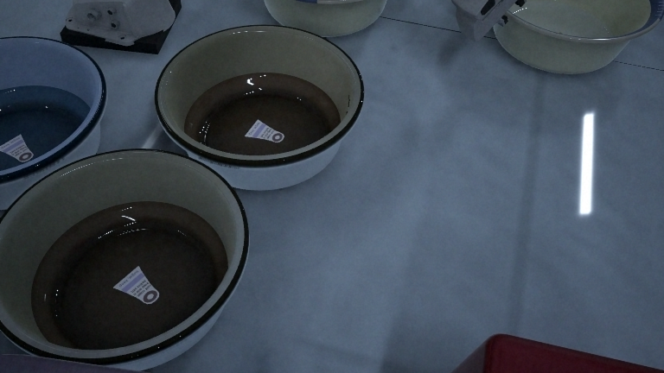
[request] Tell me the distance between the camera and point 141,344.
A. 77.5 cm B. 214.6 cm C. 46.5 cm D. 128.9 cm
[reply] A
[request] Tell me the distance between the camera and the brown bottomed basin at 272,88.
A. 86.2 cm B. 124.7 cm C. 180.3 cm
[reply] B
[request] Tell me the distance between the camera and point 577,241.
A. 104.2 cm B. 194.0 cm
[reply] A
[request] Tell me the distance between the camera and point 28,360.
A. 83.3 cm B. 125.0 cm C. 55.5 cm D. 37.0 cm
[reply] C
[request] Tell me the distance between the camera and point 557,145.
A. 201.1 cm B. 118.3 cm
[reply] B
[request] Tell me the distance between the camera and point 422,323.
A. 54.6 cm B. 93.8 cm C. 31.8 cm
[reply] B
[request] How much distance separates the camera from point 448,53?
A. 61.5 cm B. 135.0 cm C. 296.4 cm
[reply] B
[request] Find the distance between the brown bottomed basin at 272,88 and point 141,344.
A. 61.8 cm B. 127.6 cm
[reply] A
